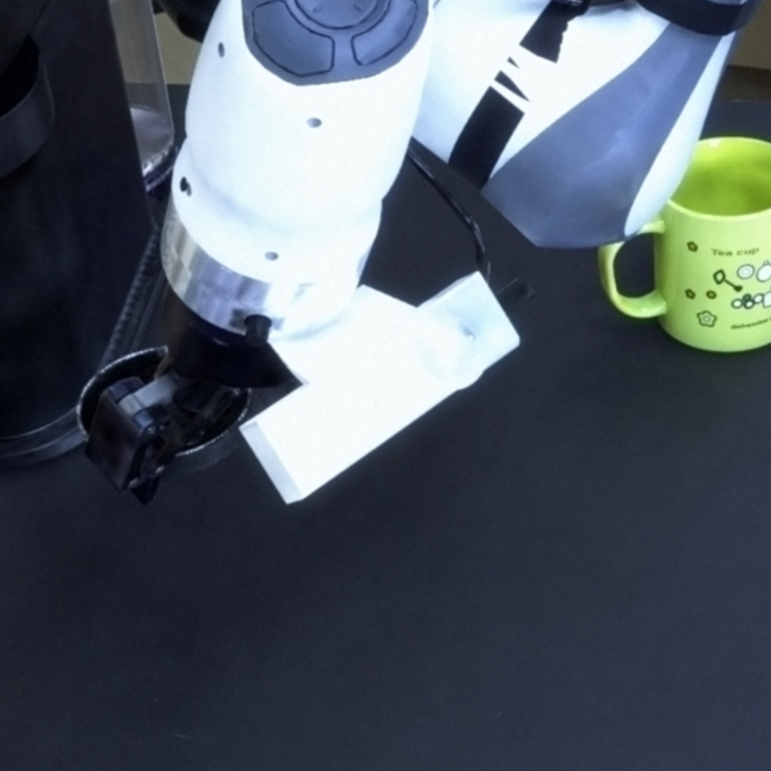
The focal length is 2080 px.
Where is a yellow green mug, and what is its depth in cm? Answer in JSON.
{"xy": [733, 239], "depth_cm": 116.6}
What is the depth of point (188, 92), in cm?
150.2
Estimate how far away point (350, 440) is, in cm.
88.3
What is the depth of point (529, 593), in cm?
108.8
